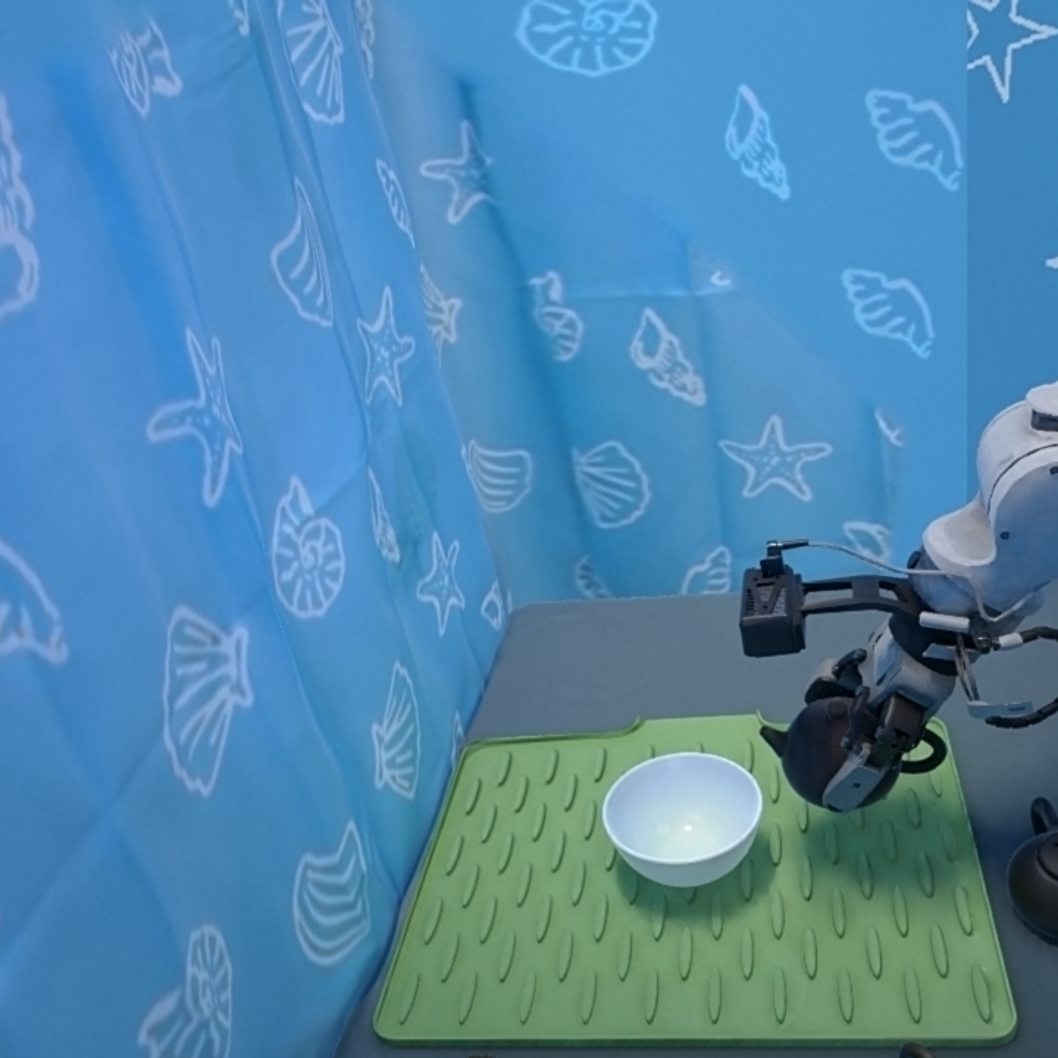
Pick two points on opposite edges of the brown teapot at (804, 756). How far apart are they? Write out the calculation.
Actual size: about 5.9 cm
Edge pixels: (766, 724), (830, 779)
Size in pixels = sqrt((830 - 766)^2 + (779 - 724)^2) = 84 px
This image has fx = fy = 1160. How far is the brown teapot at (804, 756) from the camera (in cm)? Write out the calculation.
Depth = focal length * actual size / size in pixels = 1160 * 5.9 / 84 = 81.5 cm
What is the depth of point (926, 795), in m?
0.869
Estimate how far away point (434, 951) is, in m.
0.805
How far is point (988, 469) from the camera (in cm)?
67.5
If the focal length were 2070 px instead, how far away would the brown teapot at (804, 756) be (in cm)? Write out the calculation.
Depth = focal length * actual size / size in pixels = 2070 * 5.9 / 84 = 145.4 cm
